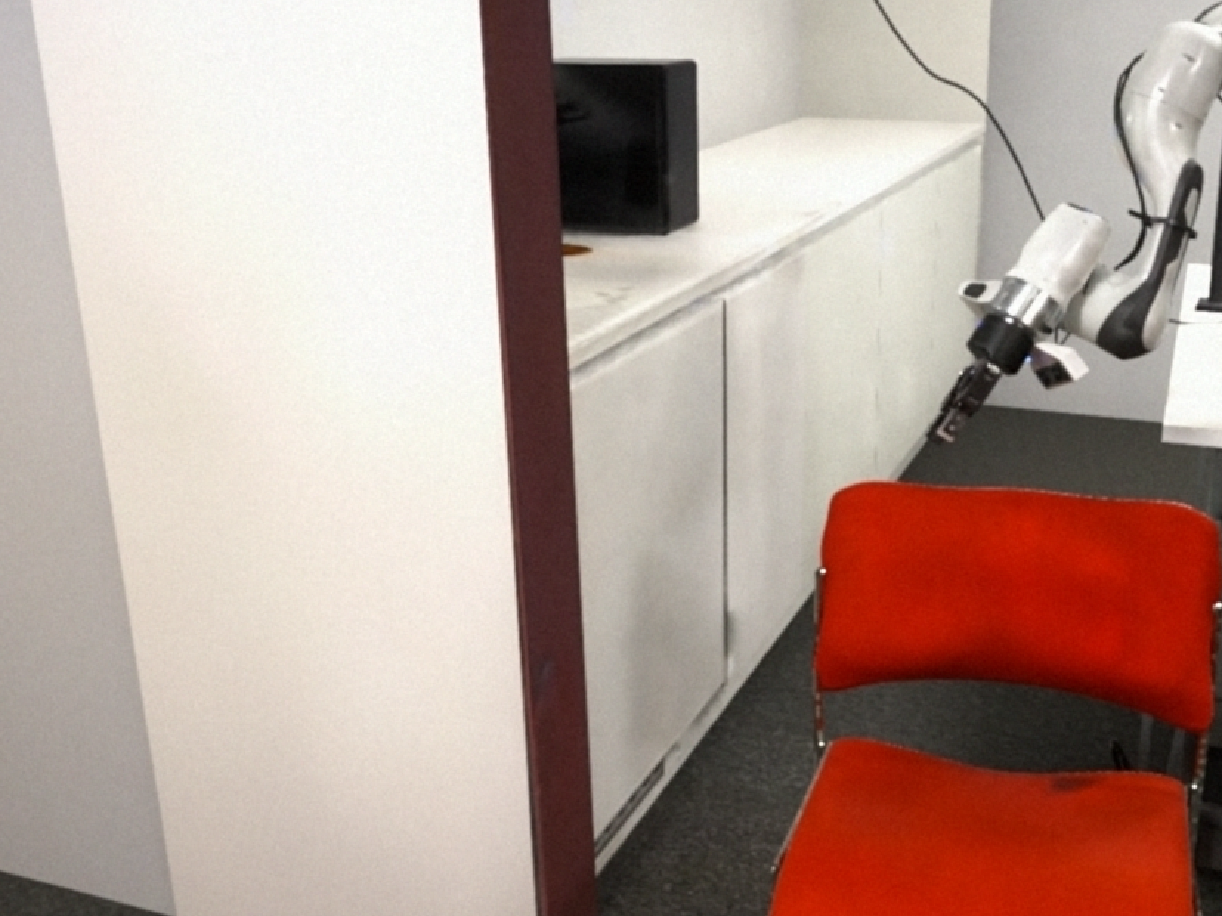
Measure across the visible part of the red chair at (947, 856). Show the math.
True size ≈ 44.4 cm
Opposite edges: (781, 847), (1195, 871)
Size in the image = sqrt((1195 - 781)^2 + (871 - 847)^2) = 415 px
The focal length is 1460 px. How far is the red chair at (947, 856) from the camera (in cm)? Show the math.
Distance = focal length * true size / size in the image = 1460 * 44.4 / 415 = 156.2 cm
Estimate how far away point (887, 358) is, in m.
3.57
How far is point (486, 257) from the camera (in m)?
1.67
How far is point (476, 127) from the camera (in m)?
1.62
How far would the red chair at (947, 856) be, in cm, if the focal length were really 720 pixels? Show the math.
Distance = focal length * true size / size in the image = 720 * 44.4 / 415 = 77.0 cm
